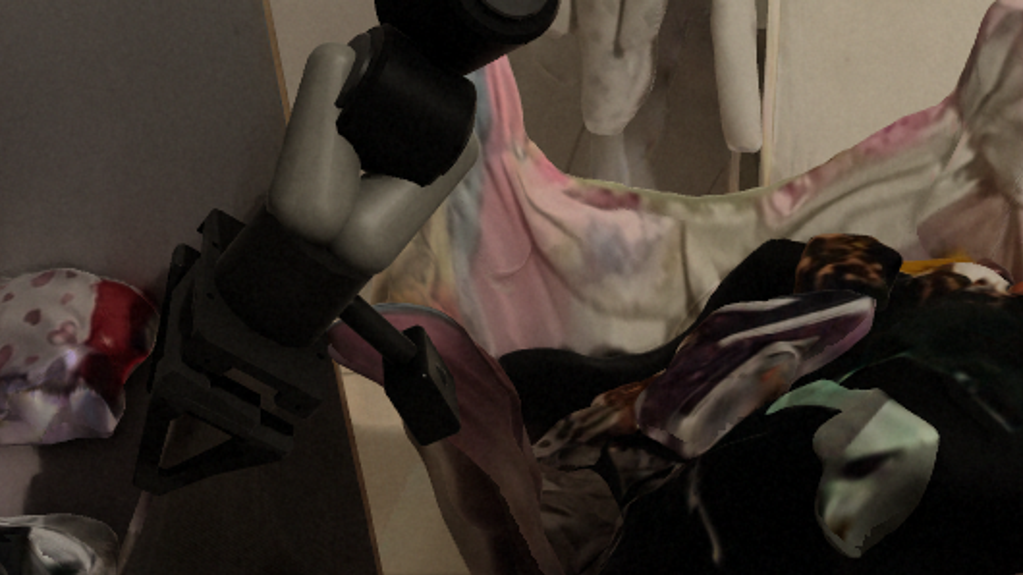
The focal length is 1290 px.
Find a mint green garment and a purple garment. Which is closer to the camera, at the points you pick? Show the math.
Mint green garment: at (892, 471), depth: about 86.6 cm
Purple garment: at (726, 388), depth: about 100.7 cm
Compare the depths: 86.6 < 100.7
Closer: mint green garment
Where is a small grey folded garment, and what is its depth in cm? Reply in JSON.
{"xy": [55, 572], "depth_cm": 63.6}
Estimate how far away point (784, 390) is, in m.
1.006
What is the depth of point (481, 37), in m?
0.526
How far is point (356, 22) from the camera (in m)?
1.865
